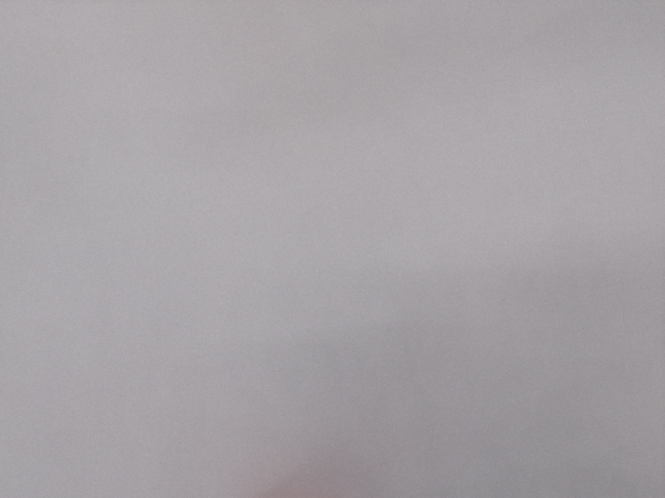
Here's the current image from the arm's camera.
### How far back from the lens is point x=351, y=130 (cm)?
22

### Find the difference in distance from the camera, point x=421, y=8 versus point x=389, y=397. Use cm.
6

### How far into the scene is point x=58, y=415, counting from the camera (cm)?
18

